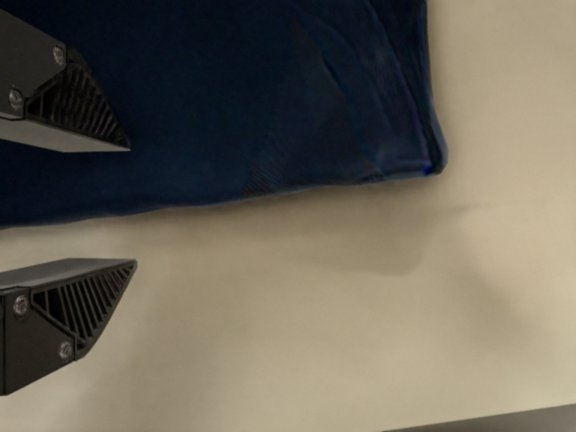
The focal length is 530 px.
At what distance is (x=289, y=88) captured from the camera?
230 mm

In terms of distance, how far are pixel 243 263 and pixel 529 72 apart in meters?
0.169

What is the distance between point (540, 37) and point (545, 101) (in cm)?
3.3

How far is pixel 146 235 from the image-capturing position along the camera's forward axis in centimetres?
24.5

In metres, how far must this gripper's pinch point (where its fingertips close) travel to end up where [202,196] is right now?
0.042

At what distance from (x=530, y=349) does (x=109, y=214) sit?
19.9 cm

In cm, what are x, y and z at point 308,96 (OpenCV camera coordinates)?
(0.9, -5.2, 23.0)

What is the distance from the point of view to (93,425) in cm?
23.4

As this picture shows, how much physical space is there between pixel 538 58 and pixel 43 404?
0.284 m

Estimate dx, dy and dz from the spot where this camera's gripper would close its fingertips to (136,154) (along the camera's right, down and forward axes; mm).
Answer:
(6, -21, 24)

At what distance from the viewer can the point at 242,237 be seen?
0.811 ft

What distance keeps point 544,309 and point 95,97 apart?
21.4 cm

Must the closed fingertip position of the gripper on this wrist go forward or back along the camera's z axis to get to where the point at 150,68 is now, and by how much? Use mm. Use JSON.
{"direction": "forward", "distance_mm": 30}

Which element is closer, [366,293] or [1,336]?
[1,336]

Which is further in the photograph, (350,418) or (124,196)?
(350,418)

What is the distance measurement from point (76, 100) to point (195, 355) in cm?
12.9

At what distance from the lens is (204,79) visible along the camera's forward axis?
227 mm

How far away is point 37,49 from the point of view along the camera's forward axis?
0.136 meters

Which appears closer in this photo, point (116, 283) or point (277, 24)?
point (116, 283)

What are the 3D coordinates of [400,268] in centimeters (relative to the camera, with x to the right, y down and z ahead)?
(5.3, 2.4, 24.8)

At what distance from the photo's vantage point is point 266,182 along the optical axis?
0.224m

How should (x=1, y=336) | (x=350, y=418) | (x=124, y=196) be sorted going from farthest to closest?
1. (x=350, y=418)
2. (x=124, y=196)
3. (x=1, y=336)

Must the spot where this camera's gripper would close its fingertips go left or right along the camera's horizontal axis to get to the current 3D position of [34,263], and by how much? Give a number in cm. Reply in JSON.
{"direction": "left", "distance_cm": 4.6}

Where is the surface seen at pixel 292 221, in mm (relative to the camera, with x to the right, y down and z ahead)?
(2, 3, 249)

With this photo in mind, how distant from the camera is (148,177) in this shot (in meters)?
0.219

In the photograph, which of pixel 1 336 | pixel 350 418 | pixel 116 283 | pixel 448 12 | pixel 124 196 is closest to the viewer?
pixel 1 336

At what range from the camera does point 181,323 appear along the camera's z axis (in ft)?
0.790
